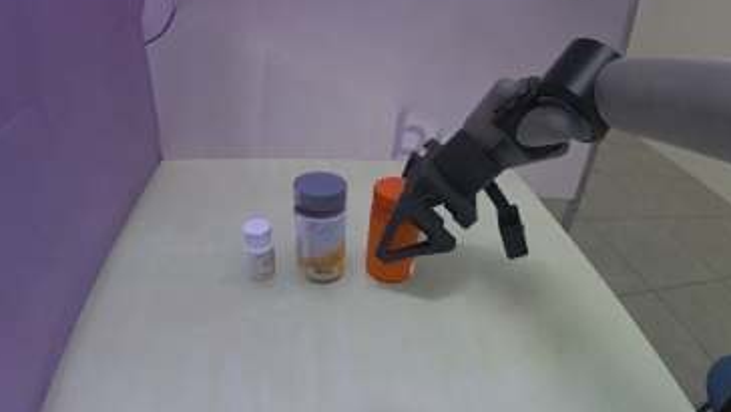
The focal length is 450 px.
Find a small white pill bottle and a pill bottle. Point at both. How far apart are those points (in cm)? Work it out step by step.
Small white pill bottle: pixel (262, 274), depth ≈ 44.9 cm
Pill bottle: pixel (310, 232), depth ≈ 42.7 cm
Gap across the image ≈ 7.0 cm
Depth gap = 44.9 - 42.7 = 2.2 cm
Total distance = √(gap across the image² + depth gap²) = √(7.0² + 2.2²) = 7.3 cm
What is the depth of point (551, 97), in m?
0.290
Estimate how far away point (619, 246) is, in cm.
210.7
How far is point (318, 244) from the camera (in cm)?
43.5
